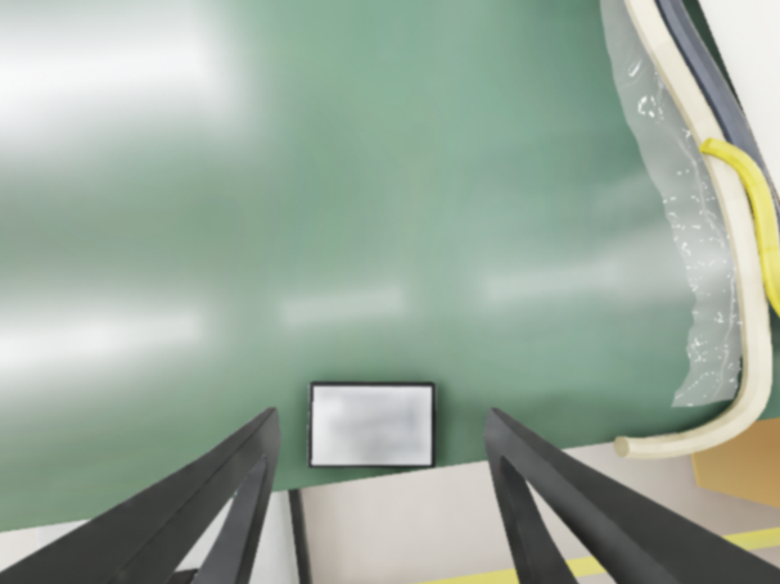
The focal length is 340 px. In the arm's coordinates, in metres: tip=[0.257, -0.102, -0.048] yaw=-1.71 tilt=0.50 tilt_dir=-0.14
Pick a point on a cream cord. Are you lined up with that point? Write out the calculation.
Cream cord: at (751, 335)
Going straight down, the gripper lands at: (381, 406)
Offset right in the picture ≈ 0.153 m
Offset up in the picture ≈ 0.030 m
Picture right, in the arm's axes = (cos(yaw), sin(yaw)) = (cos(-1.71), sin(-1.71)) = (-0.139, -0.990)
Picture up, in the arm's axes = (-sin(yaw), cos(yaw)) = (0.990, -0.139)
Move = offset right × picture right + offset up × picture up = 0.153 × (-0.139, -0.990) + 0.030 × (0.990, -0.139) = (0.008, -0.156) m
New position = tip + move = (0.257, -0.102) + (0.008, -0.156) = (0.265, -0.258) m
Length of the move = √(0.008² + (-0.156)²) = 0.156 m
Lined up (within 0.02 m)? 0.156 ≥ 0.02, so no
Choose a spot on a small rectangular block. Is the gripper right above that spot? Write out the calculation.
Small rectangular block: at (360, 431)
Going straight down, the gripper lands at: (381, 406)
Offset right in the picture ≈ -0.008 m
Offset up in the picture ≈ -0.009 m
Picture right, in the arm's axes = (cos(yaw), sin(yaw)) = (cos(-1.71), sin(-1.71)) = (-0.139, -0.990)
Picture up, in the arm's axes = (-sin(yaw), cos(yaw)) = (0.990, -0.139)
Move = offset right × picture right + offset up × picture up = -0.008 × (-0.139, -0.990) + (-0.009) × (0.990, -0.139) = (-0.008, 0.009) m
New position = tip + move = (0.257, -0.102) + (-0.008, 0.009) = (0.249, -0.093) m
Length of the move = √((-0.008)² + 0.009²) = 0.012 m
Lined up (within 0.02 m)? 0.012 < 0.02, so yes
